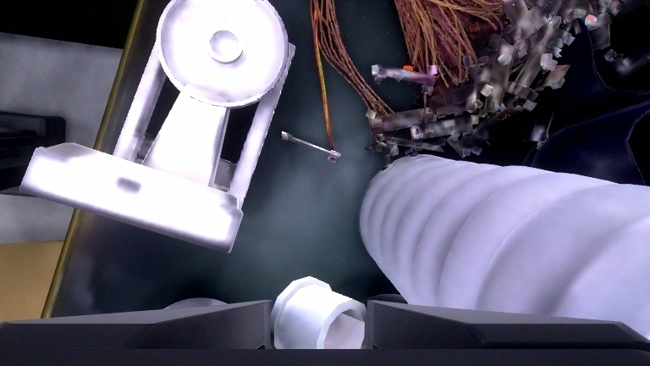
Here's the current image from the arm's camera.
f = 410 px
The surface at <382, 187> nearer to the lens than the surface at <58, 141>?
[a] Yes
[b] No
a
Guess how far the surface at <267, 88> is from the lens.
[a] 64.2 cm
[b] 29.7 cm
[c] 20.2 cm
[d] 43.7 cm
b
Give me the direct distance from the surface at <425, 179> to the surface at <483, 1>.
[a] 27.9 cm
[b] 3.3 cm
[c] 6.8 cm
[d] 13.8 cm
d
What's the 3D distance the surface at <450, 130> to the surface at <58, 141>?
[a] 82.2 cm
[b] 26.6 cm
[c] 46.8 cm
a
I'd like to know how much farther the surface at <450, 130> is than the surface at <425, 179> from where the camera is.
[a] 4.3 cm
[b] 6.6 cm
b
